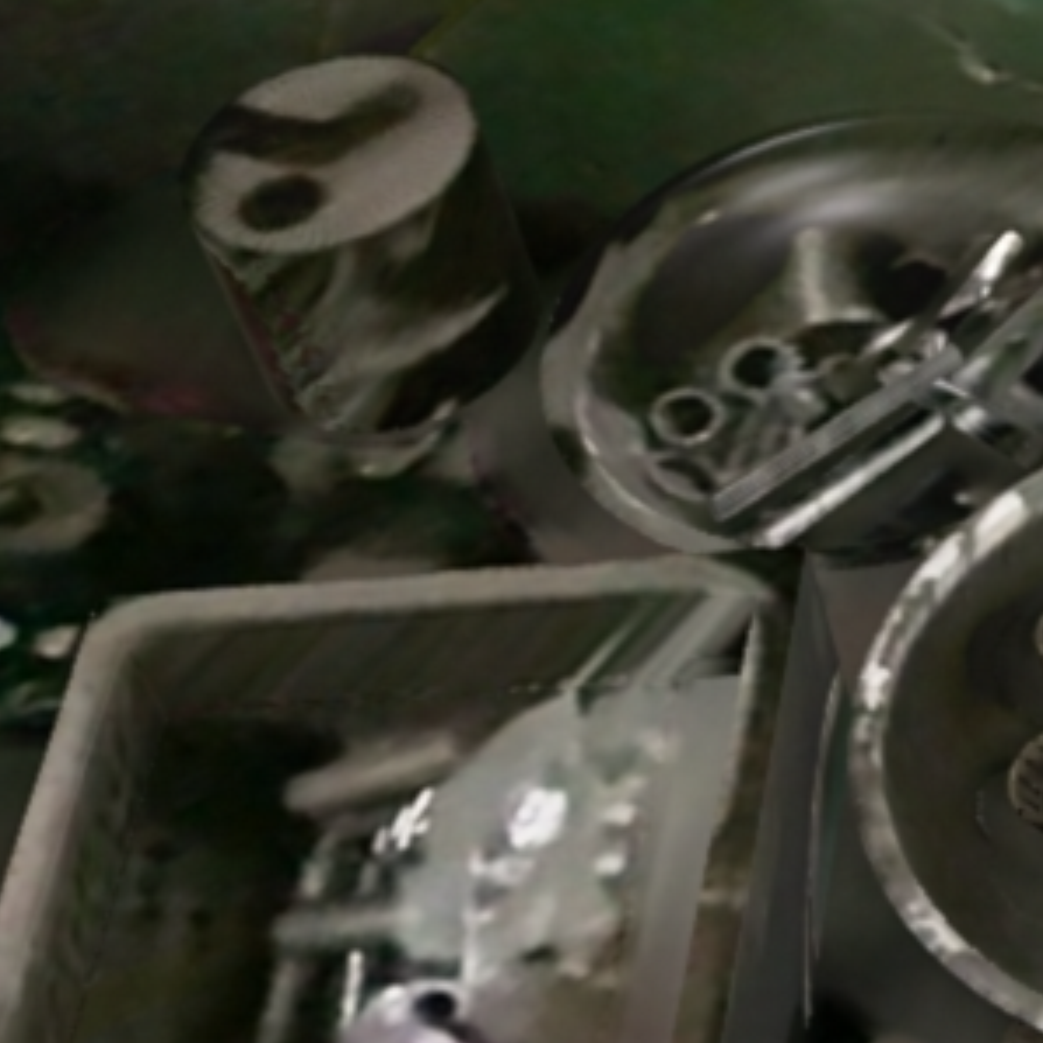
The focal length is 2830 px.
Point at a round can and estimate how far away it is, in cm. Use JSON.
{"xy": [369, 155], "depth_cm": 95.4}
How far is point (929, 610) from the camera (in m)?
0.846
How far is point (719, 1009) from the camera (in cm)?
72.3
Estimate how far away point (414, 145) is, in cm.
95.4
